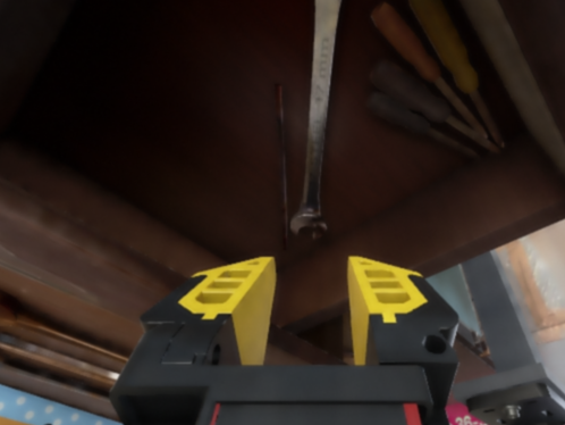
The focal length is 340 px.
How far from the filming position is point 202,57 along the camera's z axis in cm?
25.9

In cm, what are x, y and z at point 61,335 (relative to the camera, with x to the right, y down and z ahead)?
(-14.5, 8.3, 25.3)

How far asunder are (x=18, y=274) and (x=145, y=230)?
0.155 m

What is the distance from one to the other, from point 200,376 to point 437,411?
6.3 centimetres

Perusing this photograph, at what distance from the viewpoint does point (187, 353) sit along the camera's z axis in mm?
84

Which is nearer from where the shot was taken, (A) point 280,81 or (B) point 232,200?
(A) point 280,81

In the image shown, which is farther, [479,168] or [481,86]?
[479,168]

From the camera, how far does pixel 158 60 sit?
26.6 centimetres

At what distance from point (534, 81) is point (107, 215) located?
354 millimetres

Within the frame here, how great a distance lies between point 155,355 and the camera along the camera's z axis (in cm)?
8.5

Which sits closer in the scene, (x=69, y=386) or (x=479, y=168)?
(x=479, y=168)

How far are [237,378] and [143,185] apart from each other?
0.310 metres

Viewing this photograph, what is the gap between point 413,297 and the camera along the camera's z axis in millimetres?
104

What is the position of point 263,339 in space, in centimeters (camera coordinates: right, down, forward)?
(-0.7, 5.2, 14.3)

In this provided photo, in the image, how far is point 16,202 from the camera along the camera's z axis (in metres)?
0.185

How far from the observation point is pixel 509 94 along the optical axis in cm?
23.8

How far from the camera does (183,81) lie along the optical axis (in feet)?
0.898
